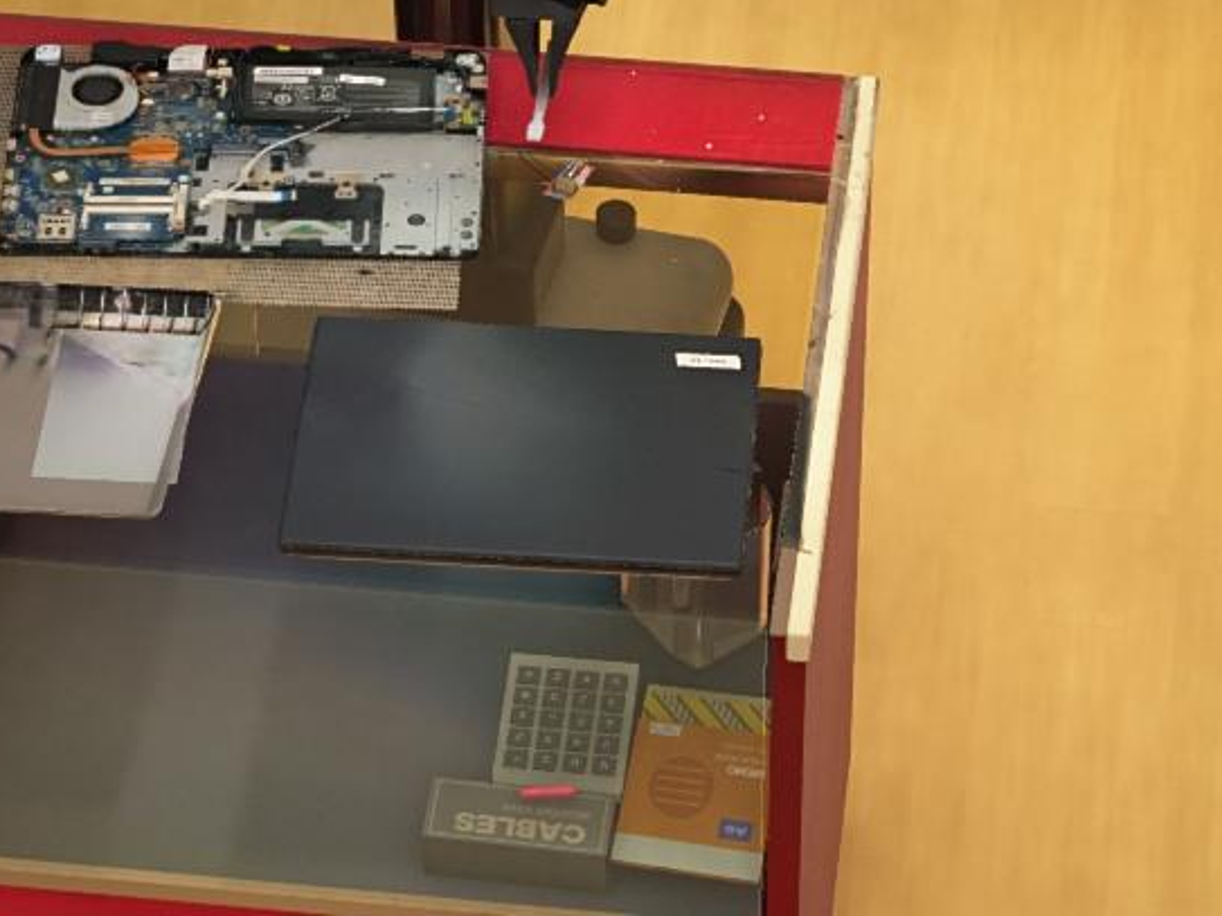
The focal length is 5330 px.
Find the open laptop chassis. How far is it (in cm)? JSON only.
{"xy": [106, 196], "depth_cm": 424.8}
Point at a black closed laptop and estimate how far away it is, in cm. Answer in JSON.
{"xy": [428, 410], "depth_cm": 404.3}
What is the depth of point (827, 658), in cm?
429.5
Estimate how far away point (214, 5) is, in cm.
578.8
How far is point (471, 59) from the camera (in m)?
4.361
